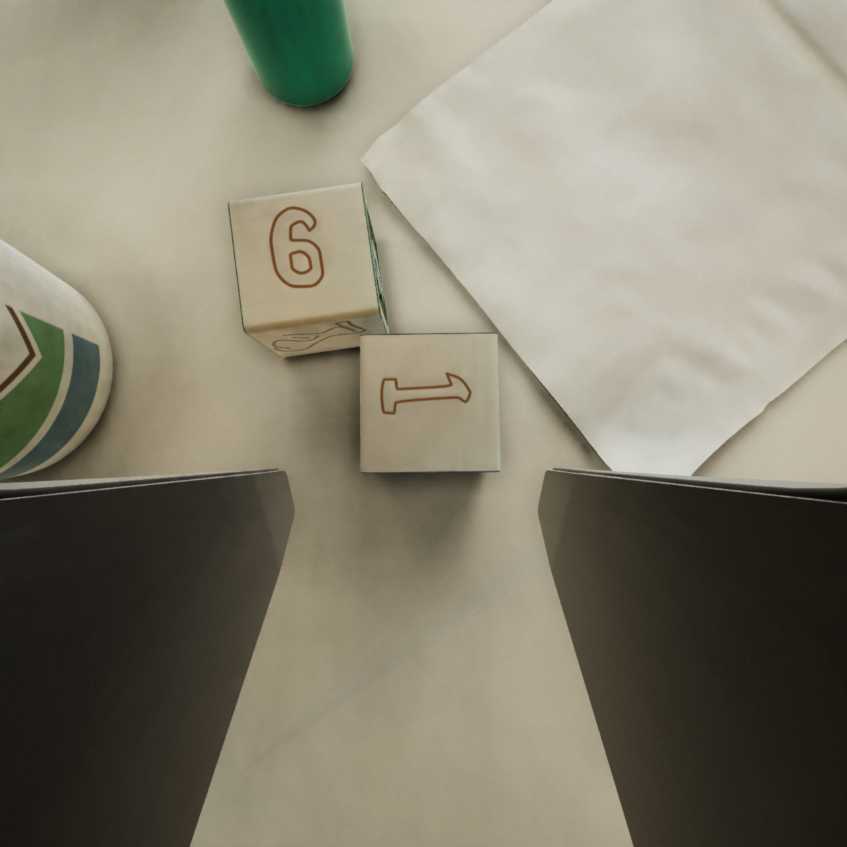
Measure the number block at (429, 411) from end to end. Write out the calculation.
True size: about 3.0 cm
Opposite edges: (428, 332), (430, 473)
Size in pixels = sqrt((430 - 428)^2 + (473 - 332)^2) = 141 px
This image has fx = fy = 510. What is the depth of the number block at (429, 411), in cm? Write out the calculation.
Distance from the camera = focal length * true size / size in pixels = 510 * 3.0 / 141 = 10.9 cm
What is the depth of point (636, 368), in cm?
13.9
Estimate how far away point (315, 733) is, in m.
0.135
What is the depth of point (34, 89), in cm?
14.8
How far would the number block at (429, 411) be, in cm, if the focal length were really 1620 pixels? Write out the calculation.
Distance from the camera = focal length * true size / size in pixels = 1620 * 3.0 / 141 = 34.5 cm
